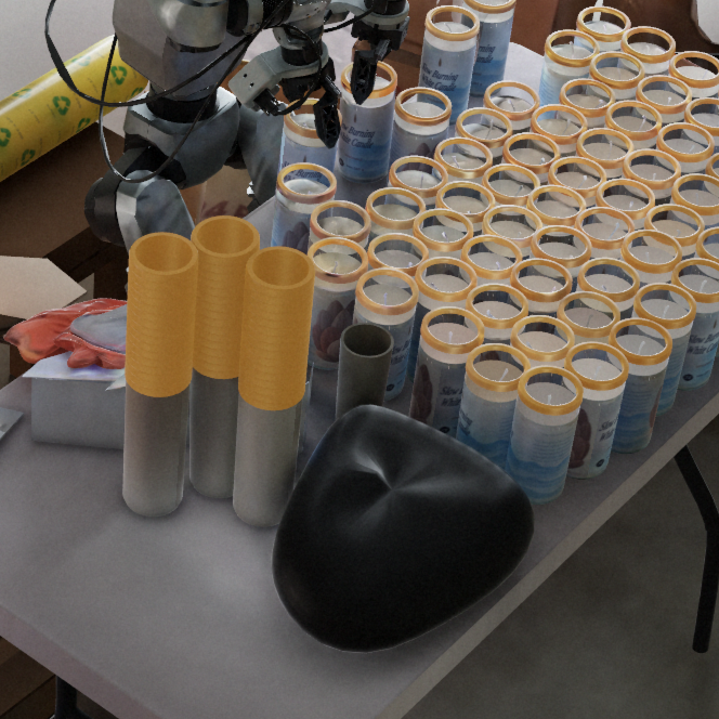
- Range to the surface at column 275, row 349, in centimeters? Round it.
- 243 cm
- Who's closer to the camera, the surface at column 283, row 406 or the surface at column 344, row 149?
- The surface at column 283, row 406
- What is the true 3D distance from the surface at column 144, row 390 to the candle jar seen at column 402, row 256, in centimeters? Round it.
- 43 cm
